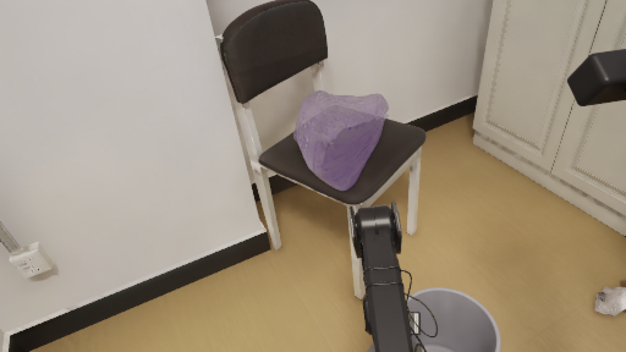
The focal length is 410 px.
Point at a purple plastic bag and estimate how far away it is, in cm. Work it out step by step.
Pixel: (349, 131)
Edges: (297, 118), (374, 147)
Apparent size = √((374 - 297)² + (147 - 118)²) = 82 px
True size ≈ 23.4 cm
Distance from the camera = focal length × true size / apparent size = 410 × 23.4 / 82 = 117.0 cm
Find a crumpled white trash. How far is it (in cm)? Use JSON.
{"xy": [603, 300], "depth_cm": 117.8}
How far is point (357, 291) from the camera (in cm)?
126.4
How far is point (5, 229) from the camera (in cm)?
103.1
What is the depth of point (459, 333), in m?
1.062
